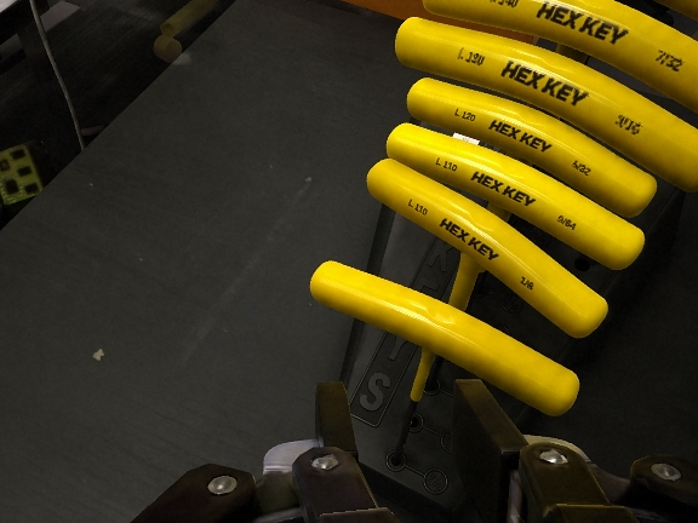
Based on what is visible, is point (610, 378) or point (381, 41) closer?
point (610, 378)

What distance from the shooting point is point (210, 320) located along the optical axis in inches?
11.81

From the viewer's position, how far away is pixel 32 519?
24.2 cm

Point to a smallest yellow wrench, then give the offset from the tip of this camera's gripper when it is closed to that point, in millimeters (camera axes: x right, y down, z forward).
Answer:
(350,296), offset (-11, -29, 20)

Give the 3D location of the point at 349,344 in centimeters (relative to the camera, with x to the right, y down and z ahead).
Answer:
(0.0, 3.7, 29.1)

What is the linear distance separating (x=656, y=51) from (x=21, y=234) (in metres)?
0.293

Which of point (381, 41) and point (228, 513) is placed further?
point (381, 41)

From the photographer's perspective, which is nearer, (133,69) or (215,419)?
(215,419)

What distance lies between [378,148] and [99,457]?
221 millimetres

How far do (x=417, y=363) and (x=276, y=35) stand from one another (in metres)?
0.273

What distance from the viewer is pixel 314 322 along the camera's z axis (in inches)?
11.90

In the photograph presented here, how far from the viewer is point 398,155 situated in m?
0.202

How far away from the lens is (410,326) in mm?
179

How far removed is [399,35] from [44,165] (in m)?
1.171

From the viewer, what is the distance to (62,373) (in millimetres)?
279

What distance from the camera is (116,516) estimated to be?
0.244 metres

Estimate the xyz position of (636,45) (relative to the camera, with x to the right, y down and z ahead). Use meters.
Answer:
(0.080, -0.060, 0.186)

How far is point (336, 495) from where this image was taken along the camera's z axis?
107mm
